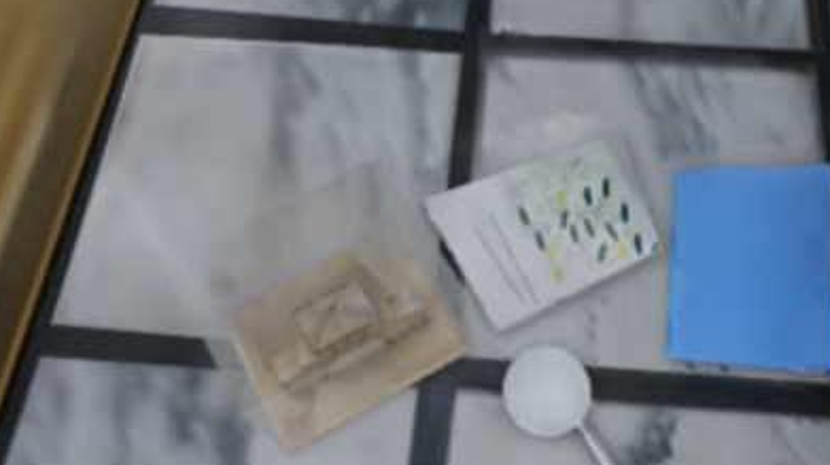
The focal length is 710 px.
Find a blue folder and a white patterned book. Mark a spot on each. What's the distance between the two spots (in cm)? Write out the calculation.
Blue folder: pixel (741, 257), depth: about 101.7 cm
White patterned book: pixel (508, 245), depth: about 102.1 cm
Offset across the image: about 33.4 cm
Depth offset = 102.1 - 101.7 = 0.4 cm
Total distance = sqrt(offset across the image^2 + depth offset^2) = sqrt(33.4^2 + 0.4^2) = 33.4 cm
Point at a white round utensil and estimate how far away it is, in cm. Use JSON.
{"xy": [540, 400], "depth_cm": 95.1}
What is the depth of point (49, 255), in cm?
109.4
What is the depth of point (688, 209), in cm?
105.2
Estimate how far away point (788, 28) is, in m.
1.190
